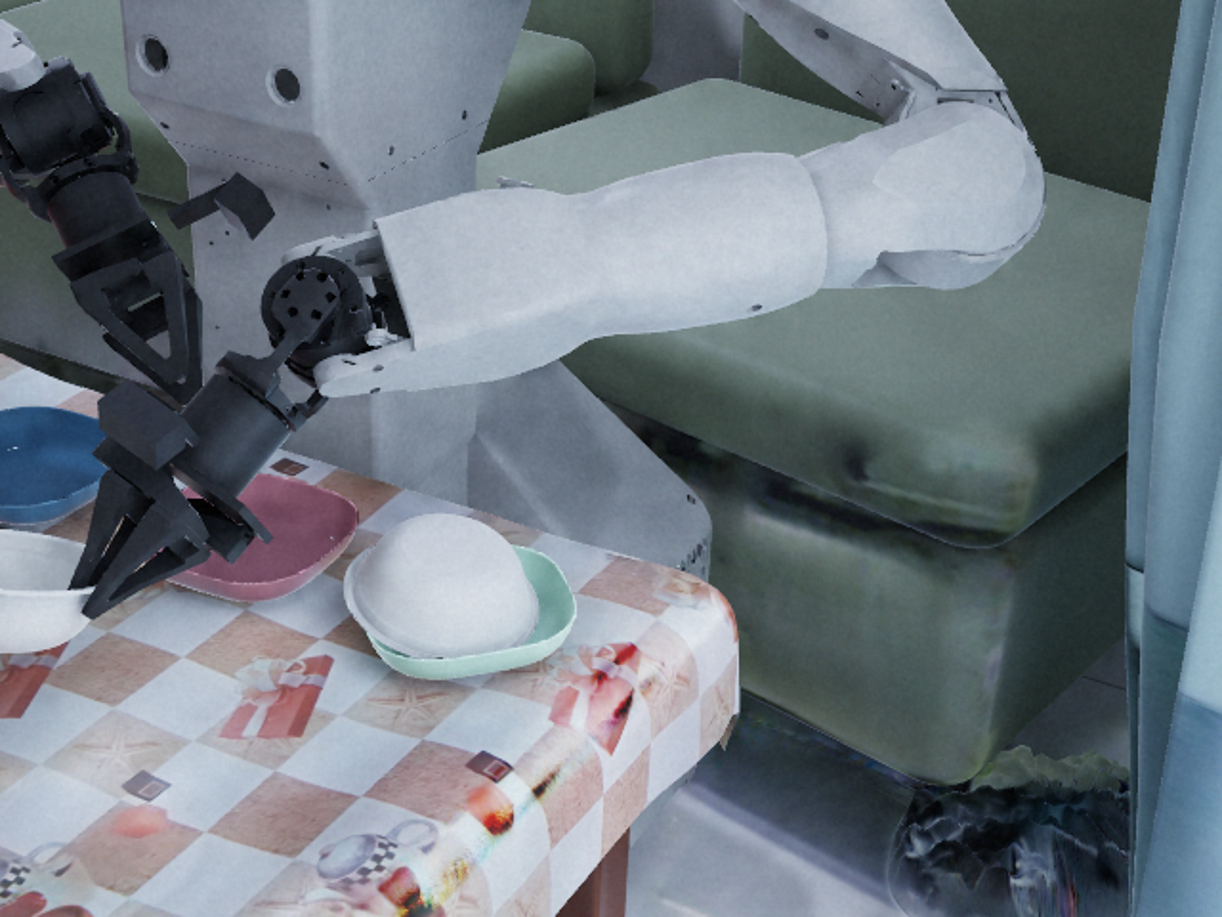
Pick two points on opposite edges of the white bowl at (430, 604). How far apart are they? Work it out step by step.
Real size ≈ 12.7 cm
Edge pixels: (343, 586), (530, 586)
Size in pixels = 530 − 343 = 187 px
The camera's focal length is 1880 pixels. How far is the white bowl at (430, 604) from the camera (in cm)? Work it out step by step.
Depth = focal length × real size ÷ size in pixels = 1880 × 12.7 ÷ 187 = 127.7 cm
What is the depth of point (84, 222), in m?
1.232
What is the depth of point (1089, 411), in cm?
185.4
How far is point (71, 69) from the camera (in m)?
1.255
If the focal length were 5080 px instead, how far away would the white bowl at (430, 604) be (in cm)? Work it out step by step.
Depth = focal length × real size ÷ size in pixels = 5080 × 12.7 ÷ 187 = 345.0 cm
